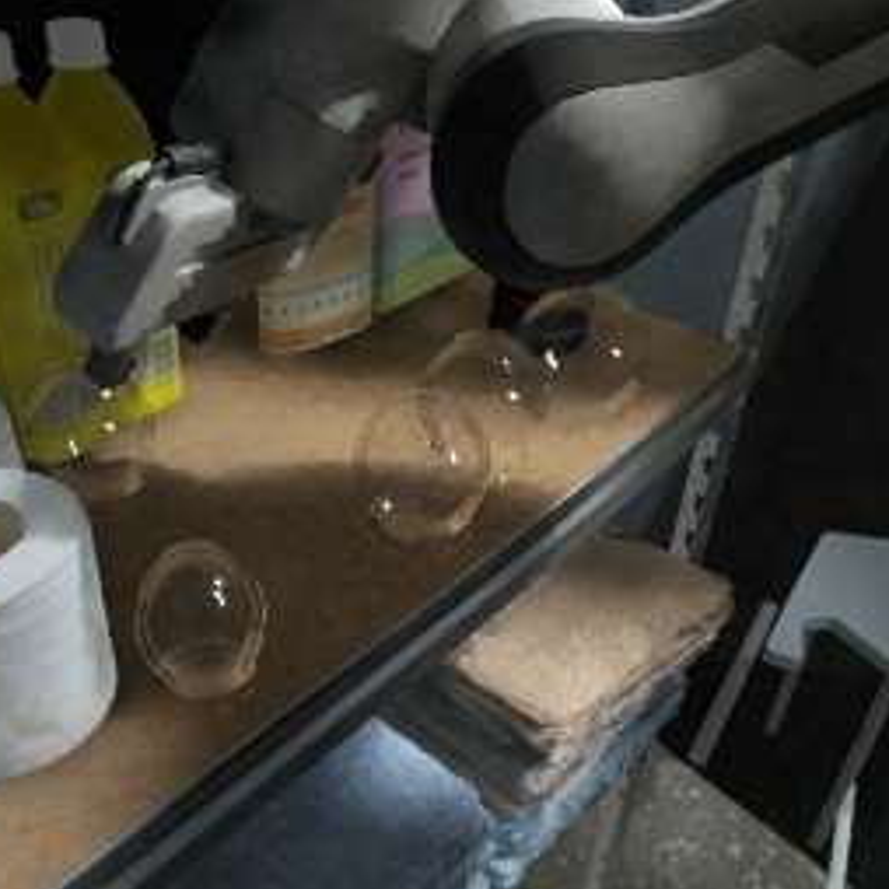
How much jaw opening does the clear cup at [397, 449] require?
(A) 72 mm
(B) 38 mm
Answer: A
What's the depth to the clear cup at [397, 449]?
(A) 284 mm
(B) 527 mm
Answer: B
